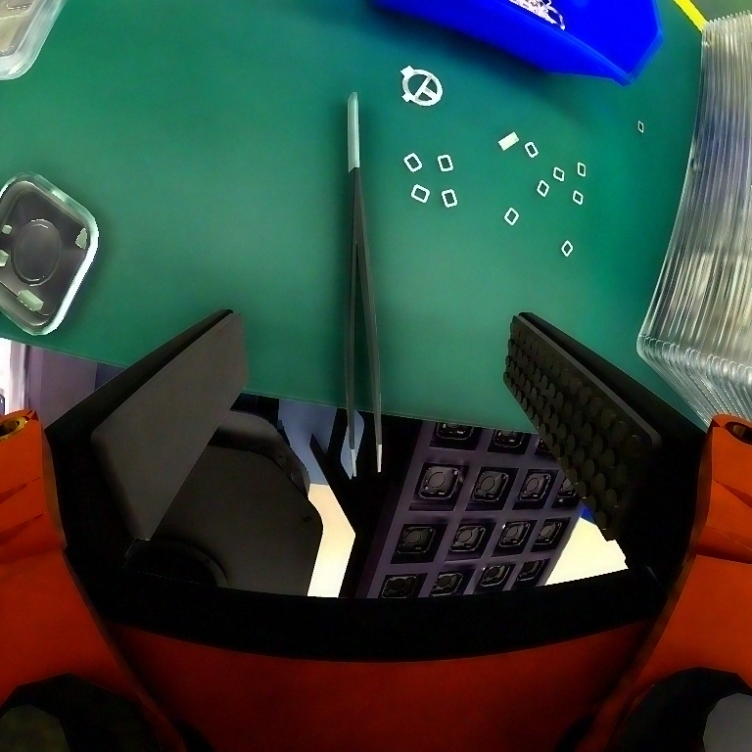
- What's the forward offset of the white ring from the fingertips along the tool axis?
(A) 3 cm (B) 5 cm
- (B)
- remaining gripper advance to the spot at pixel [139, 26]? No need to be exact.
- 2 cm
- How far does the hand have to reach forward to get level with the spot at pixel [239, 466]?
(A) 10 cm (B) 6 cm (C) 29 cm (D) 17 cm
- (C)
- Does the TCP fall short of the black tweezers after 1.1 cm along its heading?
(A) No (B) Yes
- (B)
